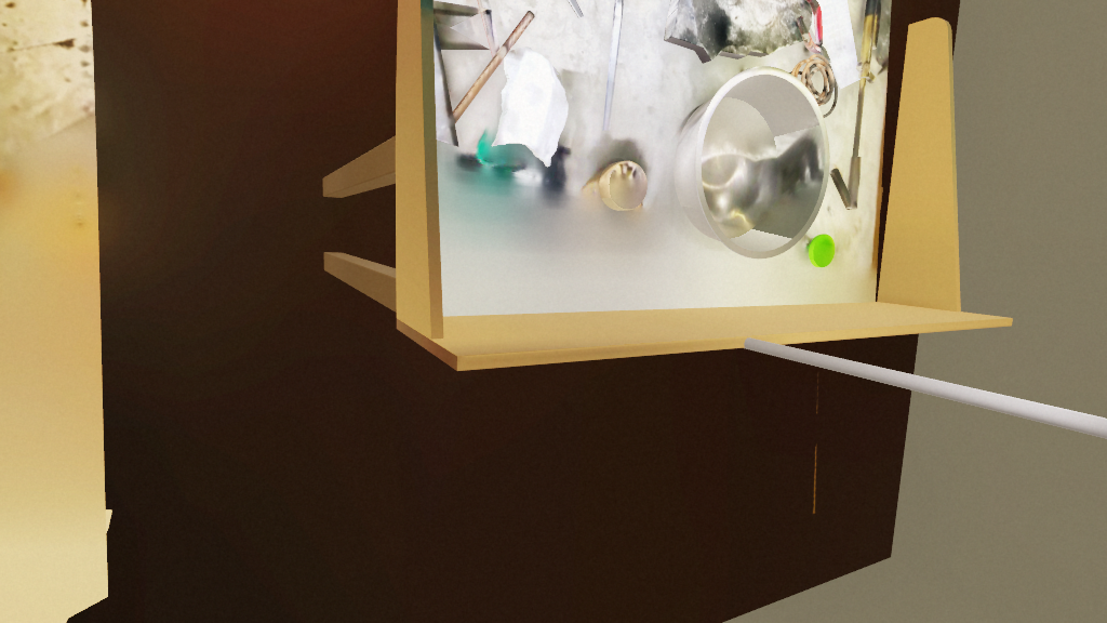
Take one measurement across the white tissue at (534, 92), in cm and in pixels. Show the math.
Real size ≈ 10.5 cm
Opposite edges: (527, 147), (540, 54)
Apparent size = √((540 − 527)² + (147 − 54)²) = 94 px
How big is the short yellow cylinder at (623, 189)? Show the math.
Real size ≈ 5.9 cm
Opposite edges: (623, 161), (623, 210)
Apparent size = 210 − 161 = 49 px
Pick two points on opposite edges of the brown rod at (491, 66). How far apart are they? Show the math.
Real size ≈ 15.0 cm
Opposite edges: (454, 117), (532, 11)
Apparent size = √((532 − 454)² + (117 − 11)²) = 132 px
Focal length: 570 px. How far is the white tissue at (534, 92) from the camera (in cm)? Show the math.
Depth = focal length × real size ÷ apparent size = 570 × 10.5 ÷ 94 = 63.7 cm
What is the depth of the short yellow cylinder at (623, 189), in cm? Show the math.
Depth = focal length × real size ÷ apparent size = 570 × 5.9 ÷ 49 = 68.6 cm
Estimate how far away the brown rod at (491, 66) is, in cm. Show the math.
Depth = focal length × real size ÷ apparent size = 570 × 15.0 ÷ 132 = 64.8 cm
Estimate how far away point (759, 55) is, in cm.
79.5
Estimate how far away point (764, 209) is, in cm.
82.2
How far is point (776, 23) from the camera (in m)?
0.787
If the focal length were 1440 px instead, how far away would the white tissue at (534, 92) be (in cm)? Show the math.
Depth = focal length × real size ÷ apparent size = 1440 × 10.5 ÷ 94 = 160.9 cm
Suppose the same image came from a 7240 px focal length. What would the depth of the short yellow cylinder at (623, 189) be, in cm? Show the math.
Depth = focal length × real size ÷ apparent size = 7240 × 5.9 ÷ 49 = 871.8 cm
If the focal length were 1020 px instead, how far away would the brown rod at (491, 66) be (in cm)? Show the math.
Depth = focal length × real size ÷ apparent size = 1020 × 15.0 ÷ 132 = 115.9 cm
